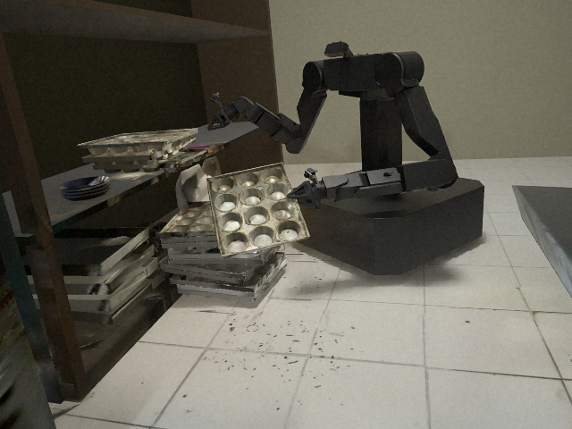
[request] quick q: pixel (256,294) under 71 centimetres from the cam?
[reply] no
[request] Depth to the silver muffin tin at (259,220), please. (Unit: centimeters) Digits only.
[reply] 140
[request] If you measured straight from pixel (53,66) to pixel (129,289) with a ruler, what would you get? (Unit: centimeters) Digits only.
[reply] 90
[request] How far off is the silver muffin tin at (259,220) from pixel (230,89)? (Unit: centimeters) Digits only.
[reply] 160
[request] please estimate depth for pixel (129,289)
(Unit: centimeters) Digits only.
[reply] 134
